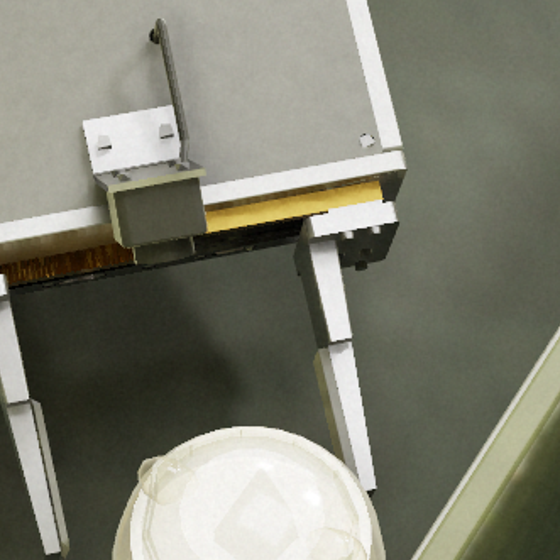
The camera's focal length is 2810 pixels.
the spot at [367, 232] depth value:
805 mm
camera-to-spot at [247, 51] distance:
812 mm
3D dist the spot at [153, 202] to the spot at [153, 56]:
62 mm
